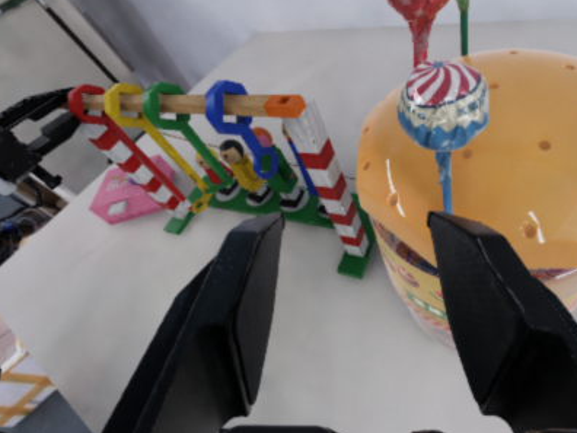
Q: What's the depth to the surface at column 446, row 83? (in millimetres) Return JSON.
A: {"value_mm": 80}
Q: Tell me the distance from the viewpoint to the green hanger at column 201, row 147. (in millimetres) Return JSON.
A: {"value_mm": 314}
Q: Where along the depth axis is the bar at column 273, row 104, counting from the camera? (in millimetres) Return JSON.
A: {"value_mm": 211}
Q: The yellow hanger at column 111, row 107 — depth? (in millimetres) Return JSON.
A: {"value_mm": 304}
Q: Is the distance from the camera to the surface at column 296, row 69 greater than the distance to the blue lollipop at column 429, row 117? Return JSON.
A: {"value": true}
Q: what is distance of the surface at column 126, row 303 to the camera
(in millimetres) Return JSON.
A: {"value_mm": 487}
